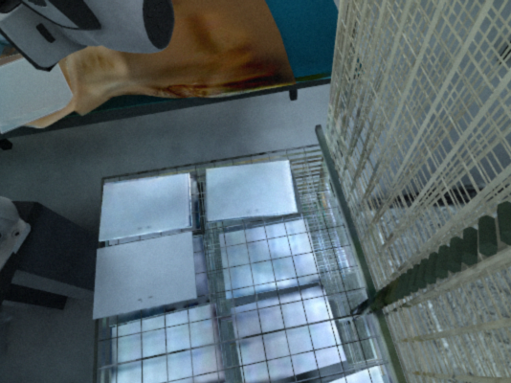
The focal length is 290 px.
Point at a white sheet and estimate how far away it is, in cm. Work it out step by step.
Position in the image: (144, 203)
Endpoints: (101, 212), (191, 201)
Size in pixels = √((191 - 101)² + (212 - 201)²) = 91 px
Physical size ≈ 23.5 cm
Distance from the camera = focal length × physical size / size in pixels = 290 × 23.5 / 91 = 74.9 cm
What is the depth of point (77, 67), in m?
0.699
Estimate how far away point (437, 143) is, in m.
0.369
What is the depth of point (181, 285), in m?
0.685
